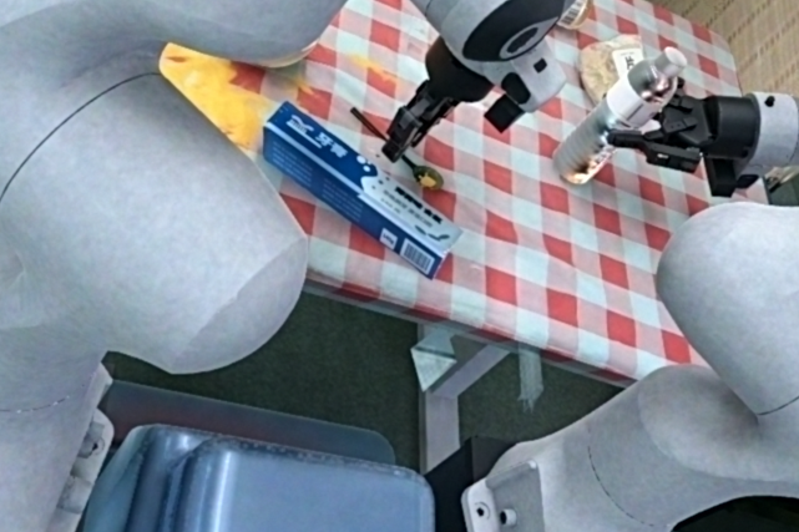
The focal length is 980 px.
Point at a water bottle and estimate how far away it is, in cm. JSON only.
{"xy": [635, 87], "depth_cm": 110.3}
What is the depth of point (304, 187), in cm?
99.8
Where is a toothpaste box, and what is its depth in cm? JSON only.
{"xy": [299, 158], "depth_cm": 97.2}
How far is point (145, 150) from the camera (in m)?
0.444
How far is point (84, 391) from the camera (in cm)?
63.7
